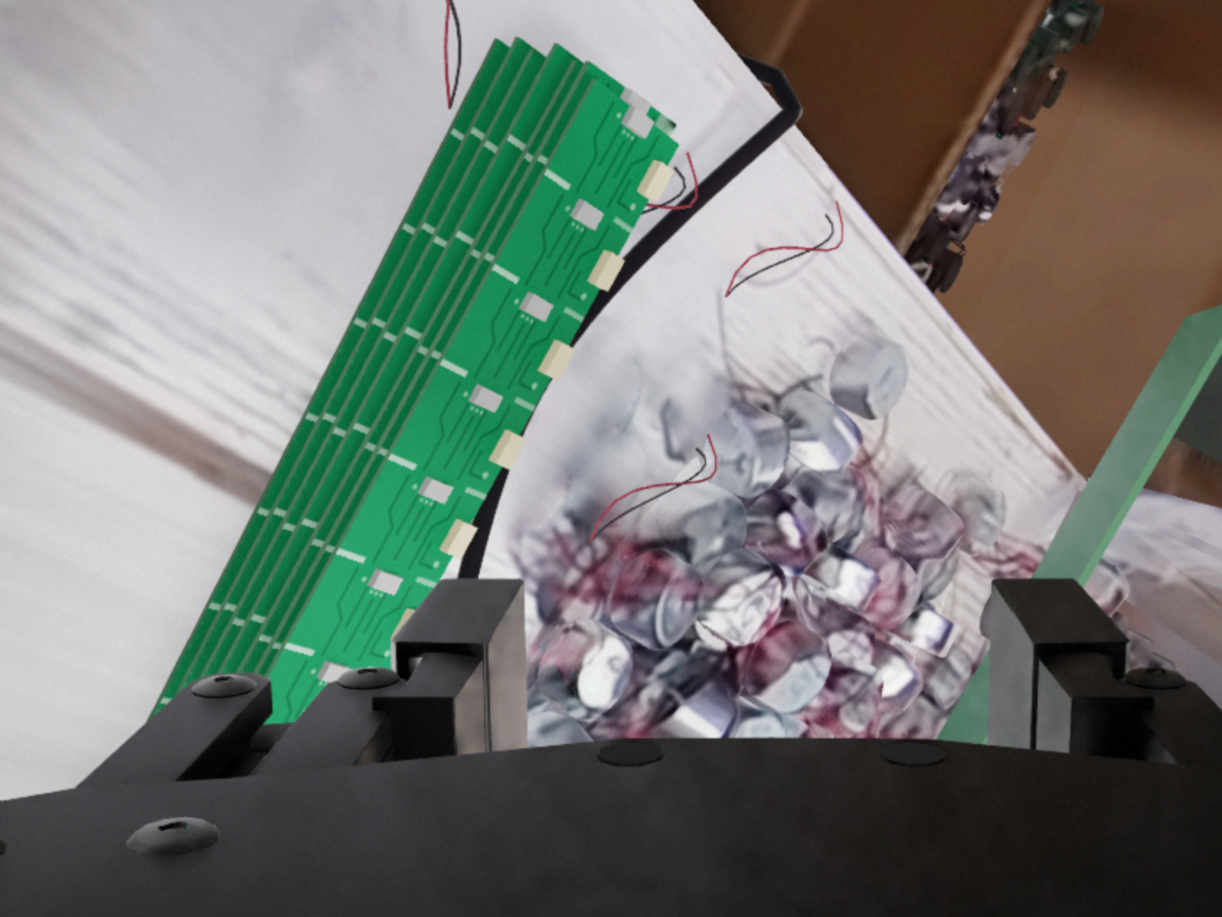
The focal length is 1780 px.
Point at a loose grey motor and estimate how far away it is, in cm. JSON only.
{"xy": [585, 649], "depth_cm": 45.2}
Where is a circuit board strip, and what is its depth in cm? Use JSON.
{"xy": [594, 189], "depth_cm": 37.0}
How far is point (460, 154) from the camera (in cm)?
37.2
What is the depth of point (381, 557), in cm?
36.8
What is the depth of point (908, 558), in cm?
57.9
